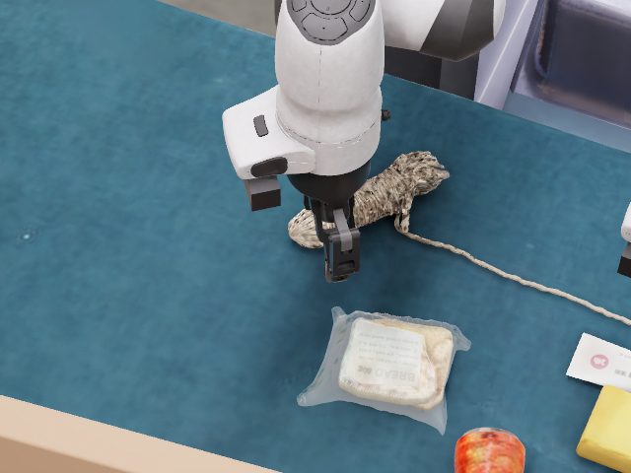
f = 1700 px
the camera and the rope cord at pixel (626, 321) less than 4 m apart? Yes or no?
yes
Between the coiled rope at pixel (379, 197) and the spot at pixel (488, 122), how far is it? Round it.
0.2 m
What is the distance between the camera and the spot at pixel (408, 421)? Round it.
1.7 m
